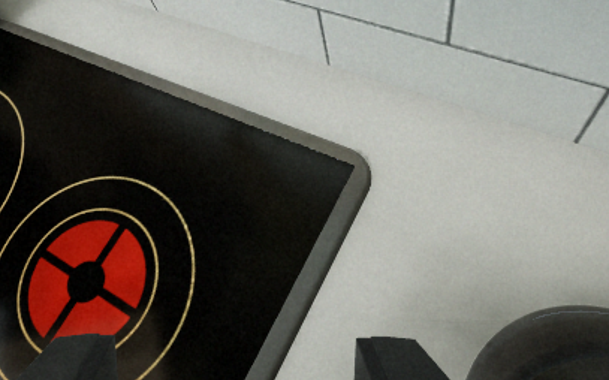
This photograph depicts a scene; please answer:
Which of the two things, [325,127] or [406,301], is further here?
[325,127]

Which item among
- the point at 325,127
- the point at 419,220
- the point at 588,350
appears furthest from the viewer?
the point at 325,127

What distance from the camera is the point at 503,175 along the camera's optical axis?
19.7 cm

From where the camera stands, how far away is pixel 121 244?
0.680 feet

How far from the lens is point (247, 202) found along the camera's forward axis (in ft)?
0.68

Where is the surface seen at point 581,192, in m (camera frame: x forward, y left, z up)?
(0.191, -0.094, 0.000)

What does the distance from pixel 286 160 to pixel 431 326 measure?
0.08m

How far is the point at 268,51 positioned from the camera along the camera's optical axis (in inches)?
9.33

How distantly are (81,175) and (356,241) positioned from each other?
123 mm

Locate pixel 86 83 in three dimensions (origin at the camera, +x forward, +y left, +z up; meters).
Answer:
(0.244, 0.107, 0.052)

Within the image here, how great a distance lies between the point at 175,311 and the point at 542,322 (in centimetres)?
12.2

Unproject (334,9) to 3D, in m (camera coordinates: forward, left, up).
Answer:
(0.191, -0.011, 0.067)

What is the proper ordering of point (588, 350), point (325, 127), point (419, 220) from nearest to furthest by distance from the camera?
point (588, 350) → point (419, 220) → point (325, 127)

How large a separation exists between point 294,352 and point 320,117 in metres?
0.09

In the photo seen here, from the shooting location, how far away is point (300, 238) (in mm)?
197

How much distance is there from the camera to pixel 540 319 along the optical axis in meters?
0.17

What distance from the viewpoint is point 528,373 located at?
6.62 inches

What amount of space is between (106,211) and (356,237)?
0.339 ft

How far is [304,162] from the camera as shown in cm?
20.9

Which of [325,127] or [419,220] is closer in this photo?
[419,220]

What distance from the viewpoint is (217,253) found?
0.20m

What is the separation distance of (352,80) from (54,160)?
13.8 centimetres

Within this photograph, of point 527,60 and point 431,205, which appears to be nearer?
point 527,60
